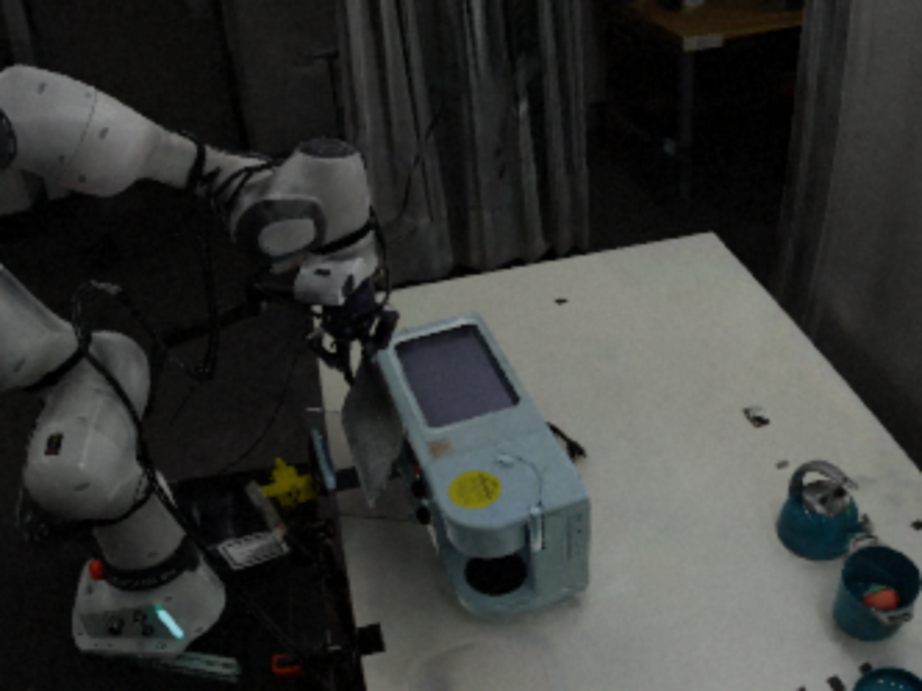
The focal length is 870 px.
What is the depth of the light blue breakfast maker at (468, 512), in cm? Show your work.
Actual size ≈ 39.0 cm
Opposite edges: (386, 380), (530, 613)
Size in pixels = sqrt((530 - 386)^2 + (613 - 380)^2) = 274 px
Depth = focal length * actual size / size in pixels = 870 * 39.0 / 274 = 123.8 cm
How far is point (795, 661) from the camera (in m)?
1.029
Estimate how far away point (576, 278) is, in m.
1.828
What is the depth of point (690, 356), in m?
1.582
